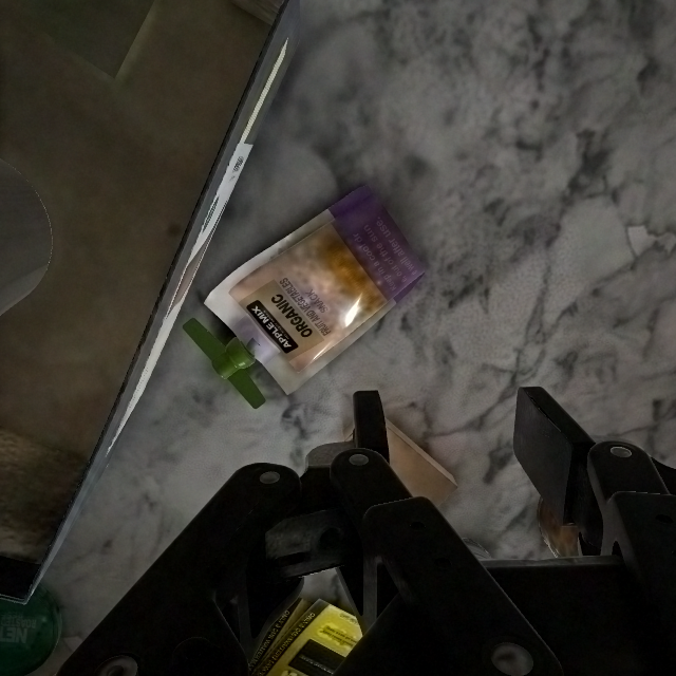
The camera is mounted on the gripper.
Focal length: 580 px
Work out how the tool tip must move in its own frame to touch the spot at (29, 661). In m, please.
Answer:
Travel 0.233 metres to the left, 0.250 metres down and 0.153 metres forward.
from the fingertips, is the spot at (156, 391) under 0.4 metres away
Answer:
yes
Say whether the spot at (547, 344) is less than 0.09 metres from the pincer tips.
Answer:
no
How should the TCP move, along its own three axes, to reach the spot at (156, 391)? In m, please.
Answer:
Measured from the fingertips in the tool frame, the spot at (156, 391) lies 0.134 metres to the left, 0.062 metres down and 0.167 metres forward.
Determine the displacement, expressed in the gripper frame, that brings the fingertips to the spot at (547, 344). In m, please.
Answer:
In gripper coordinates, the offset from the fingertips to the spot at (547, 344) is 0.101 metres to the right, 0.039 metres down and 0.178 metres forward.
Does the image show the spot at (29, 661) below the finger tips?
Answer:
Yes.
